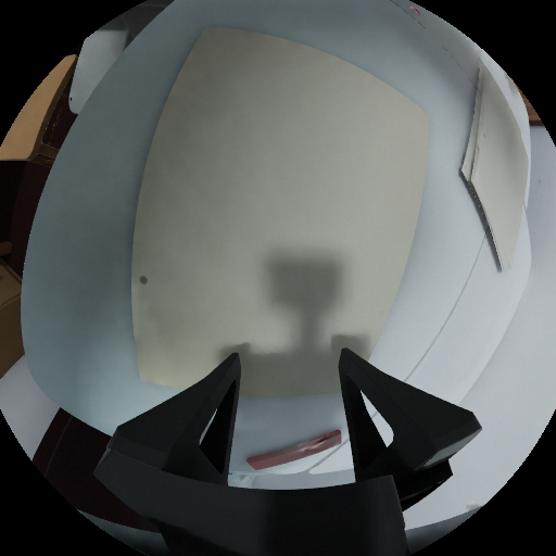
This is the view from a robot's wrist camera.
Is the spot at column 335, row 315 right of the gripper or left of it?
right

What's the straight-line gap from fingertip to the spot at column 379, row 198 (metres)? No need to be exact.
0.11 m

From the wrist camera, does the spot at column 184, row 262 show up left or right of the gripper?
left

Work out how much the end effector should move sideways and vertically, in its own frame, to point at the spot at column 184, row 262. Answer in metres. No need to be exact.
0.06 m left, 0.05 m up

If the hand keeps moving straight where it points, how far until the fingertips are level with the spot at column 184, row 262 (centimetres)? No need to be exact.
2 cm

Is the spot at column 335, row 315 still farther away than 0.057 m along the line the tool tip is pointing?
nope

